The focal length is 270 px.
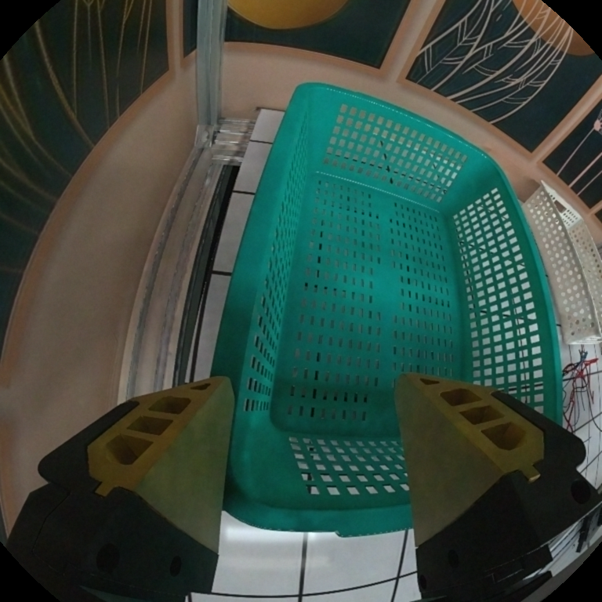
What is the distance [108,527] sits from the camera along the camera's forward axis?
0.071 ft

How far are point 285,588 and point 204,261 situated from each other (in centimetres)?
109.5

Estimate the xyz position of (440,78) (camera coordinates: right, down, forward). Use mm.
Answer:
(206, -329, 256)

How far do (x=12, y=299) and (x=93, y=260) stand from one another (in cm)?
9.1

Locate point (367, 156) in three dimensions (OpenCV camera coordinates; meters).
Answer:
(0.077, -0.168, 0.270)

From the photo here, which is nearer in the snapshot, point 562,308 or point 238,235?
point 238,235

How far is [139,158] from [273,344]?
0.224 metres

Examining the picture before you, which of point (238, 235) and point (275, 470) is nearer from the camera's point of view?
point (275, 470)

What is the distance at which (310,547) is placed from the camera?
15.5 cm

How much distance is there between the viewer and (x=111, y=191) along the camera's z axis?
17.2 centimetres

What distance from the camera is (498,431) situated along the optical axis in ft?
0.153

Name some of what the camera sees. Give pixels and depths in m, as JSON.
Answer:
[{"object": "green basket", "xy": [260, 495], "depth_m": 0.090}]

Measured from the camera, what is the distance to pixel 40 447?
9.2 centimetres

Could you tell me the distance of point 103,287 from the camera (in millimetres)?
186

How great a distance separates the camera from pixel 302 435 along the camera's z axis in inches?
7.22

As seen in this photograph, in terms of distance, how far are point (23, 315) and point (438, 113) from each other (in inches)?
21.33

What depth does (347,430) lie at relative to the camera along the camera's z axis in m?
0.198

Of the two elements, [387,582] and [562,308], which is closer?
[387,582]
